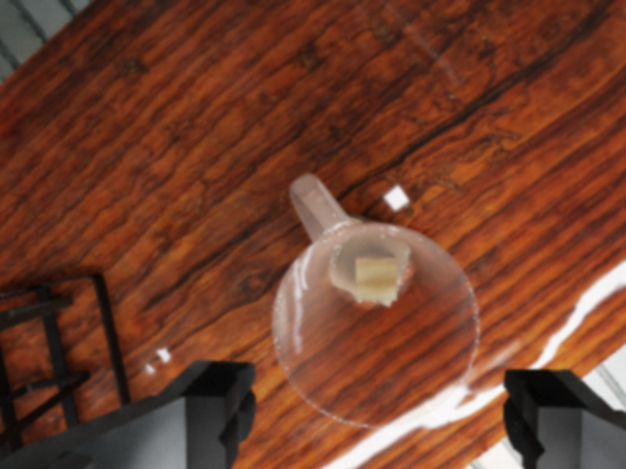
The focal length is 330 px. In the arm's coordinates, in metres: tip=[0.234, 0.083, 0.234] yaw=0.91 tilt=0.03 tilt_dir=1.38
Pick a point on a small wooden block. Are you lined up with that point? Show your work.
Small wooden block: at (370, 276)
Going straight down, the gripper lands at: (371, 265)
Gap right in the picture ≈ -0.002 m
Gap up in the picture ≈ -0.009 m
Picture right, in the arm's axes = (cos(yaw), sin(yaw)) = (cos(0.91), sin(0.91)) = (0.614, 0.790)
Picture up, in the arm's axes = (-sin(yaw), cos(yaw)) = (-0.790, 0.614)
Move = gap right × picture right + gap up × picture up = -0.002 × (0.614, 0.790) + (-0.009) × (-0.790, 0.614) = (0.006, -0.007) m
New position = tip + move = (0.234, 0.083) + (0.006, -0.007) = (0.240, 0.076) m
Length of the move = √(0.006² + (-0.007)²) = 0.009 m
Lined up (within 0.02 m)? 0.009 < 0.02, so yes
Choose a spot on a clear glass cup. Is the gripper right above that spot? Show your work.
Clear glass cup: at (317, 303)
Going straight down, the gripper lands at: (371, 265)
Gap right in the picture ≈ -0.034 m
Gap up in the picture ≈ -0.016 m
Picture right, in the arm's axes = (cos(yaw), sin(yaw)) = (cos(0.91), sin(0.91)) = (0.614, 0.790)
Picture up, in the arm's axes = (-sin(yaw), cos(yaw)) = (-0.790, 0.614)
Move = gap right × picture right + gap up × picture up = -0.034 × (0.614, 0.790) + (-0.016) × (-0.790, 0.614) = (-0.008, -0.037) m
New position = tip + move = (0.234, 0.083) + (-0.008, -0.037) = (0.226, 0.046) m
Length of the move = √((-0.008)² + (-0.037)²) = 0.038 m
Lined up (within 0.02 m)? 0.038 ≥ 0.02, so no
